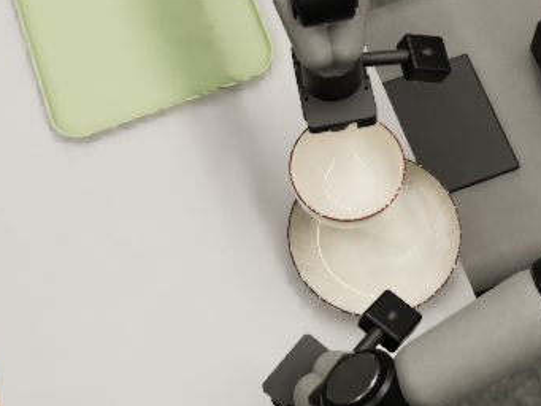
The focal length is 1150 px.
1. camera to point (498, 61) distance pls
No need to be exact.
Somewhere near 174 centimeters.
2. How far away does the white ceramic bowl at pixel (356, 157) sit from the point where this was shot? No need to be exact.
Roughly 119 centimeters.
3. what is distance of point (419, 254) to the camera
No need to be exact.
Close to 121 centimeters.
